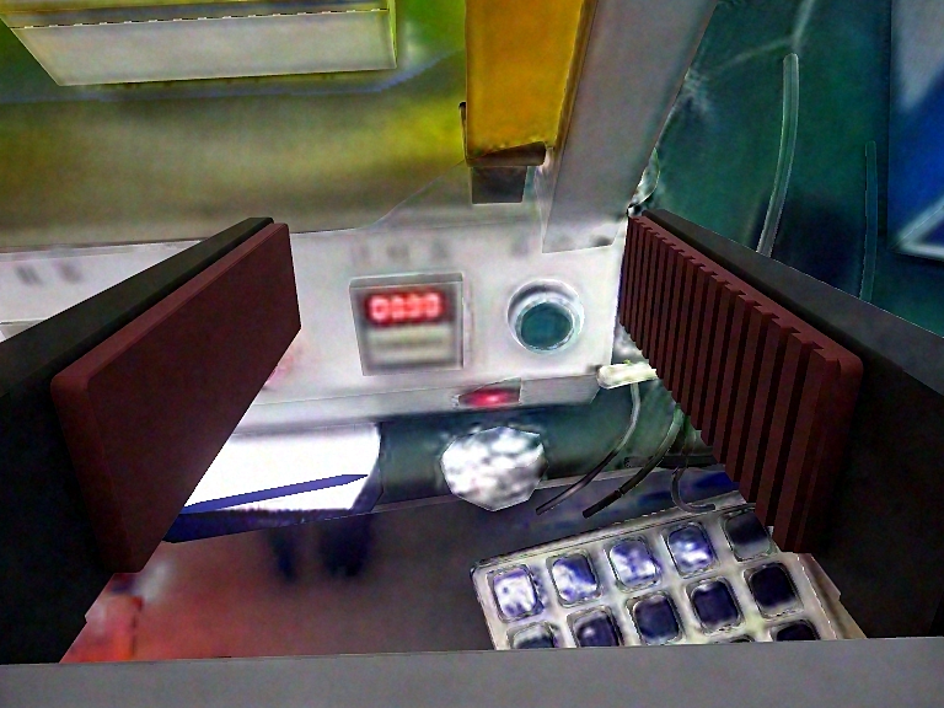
**What is the two-direction offset between the gripper axis and the crumpled ball at <499, 452>?
A. 2.3 cm left, 15.8 cm down B. 2.3 cm right, 15.8 cm up C. 2.3 cm left, 15.8 cm up D. 2.3 cm right, 15.8 cm down**
D

**What is the two-direction offset between the gripper axis and the bent hose at <789, 97>?
A. 22.1 cm right, 2.9 cm down B. 22.1 cm left, 2.9 cm down C. 22.1 cm right, 2.9 cm up D. 22.1 cm left, 2.9 cm up**
C

**What is the two-direction offset between the gripper axis and pixel <284, 121>?
A. 7.6 cm left, 2.1 cm up B. 7.6 cm left, 2.1 cm down C. 7.6 cm right, 2.1 cm up D. 7.6 cm right, 2.1 cm down**
A

**distance gripper fingertips→pixel <481, 239>?
A. 24.4 cm B. 14.6 cm**
B

